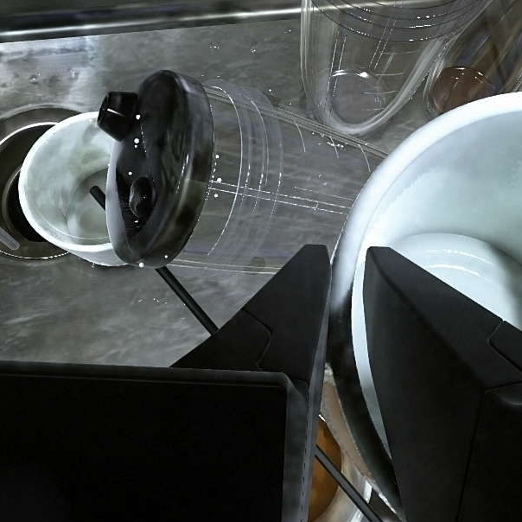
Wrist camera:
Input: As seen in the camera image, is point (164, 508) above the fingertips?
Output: No.
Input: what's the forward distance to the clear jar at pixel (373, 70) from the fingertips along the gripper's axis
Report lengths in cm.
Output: About 22.8 cm, forward only.
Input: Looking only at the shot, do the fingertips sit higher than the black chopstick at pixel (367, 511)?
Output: Yes.
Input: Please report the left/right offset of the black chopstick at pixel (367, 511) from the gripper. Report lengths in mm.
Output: It's 31 mm right.
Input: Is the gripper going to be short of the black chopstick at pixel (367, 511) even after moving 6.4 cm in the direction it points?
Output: Yes.
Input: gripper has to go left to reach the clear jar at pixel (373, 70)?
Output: No.
